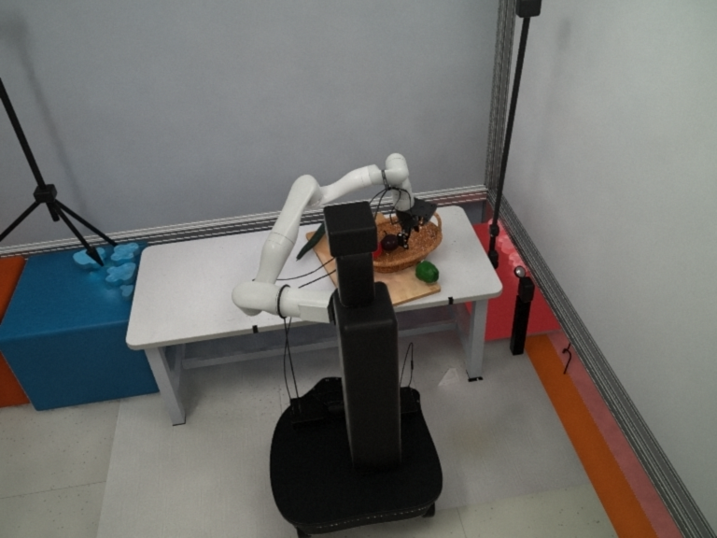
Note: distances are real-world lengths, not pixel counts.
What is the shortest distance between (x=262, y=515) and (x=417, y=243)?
120.6 centimetres

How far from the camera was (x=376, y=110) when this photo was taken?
277.6 cm

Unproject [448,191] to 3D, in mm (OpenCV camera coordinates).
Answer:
(431, -369, 3055)

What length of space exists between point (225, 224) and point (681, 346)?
1.973 meters

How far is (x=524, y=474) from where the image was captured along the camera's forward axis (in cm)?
237.8

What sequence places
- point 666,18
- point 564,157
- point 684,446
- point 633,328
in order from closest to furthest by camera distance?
1. point 666,18
2. point 684,446
3. point 633,328
4. point 564,157

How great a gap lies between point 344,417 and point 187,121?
4.514 feet

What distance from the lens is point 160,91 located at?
2.579 metres

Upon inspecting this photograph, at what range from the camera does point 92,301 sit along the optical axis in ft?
8.542

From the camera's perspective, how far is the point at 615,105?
6.193 ft

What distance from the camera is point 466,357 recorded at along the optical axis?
285.1cm

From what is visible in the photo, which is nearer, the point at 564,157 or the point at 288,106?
the point at 564,157

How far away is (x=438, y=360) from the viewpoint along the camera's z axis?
9.341 feet

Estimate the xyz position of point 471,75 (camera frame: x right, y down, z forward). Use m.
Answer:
(0.487, -0.832, 2.742)

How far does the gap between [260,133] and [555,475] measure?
5.974 feet

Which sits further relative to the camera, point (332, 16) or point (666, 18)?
point (332, 16)

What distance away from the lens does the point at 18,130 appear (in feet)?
7.574
